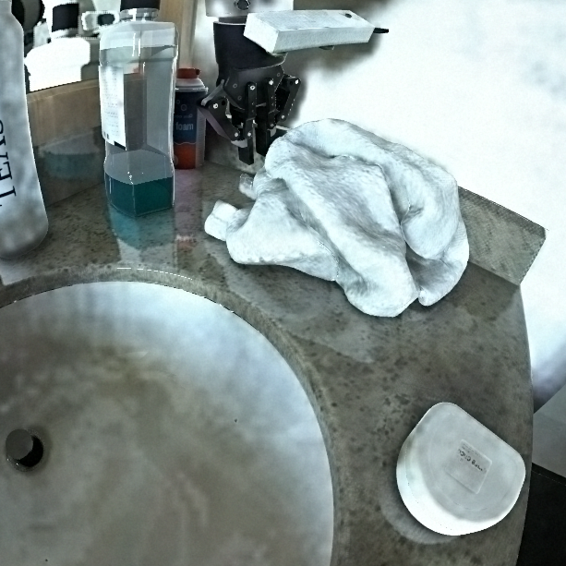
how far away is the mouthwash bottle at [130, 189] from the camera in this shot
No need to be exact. approximately 0.30 metres
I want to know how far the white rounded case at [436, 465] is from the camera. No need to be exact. approximately 0.14 metres
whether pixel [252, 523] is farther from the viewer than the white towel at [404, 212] no
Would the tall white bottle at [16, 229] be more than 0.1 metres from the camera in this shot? yes
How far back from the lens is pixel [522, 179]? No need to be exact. approximately 0.29 metres
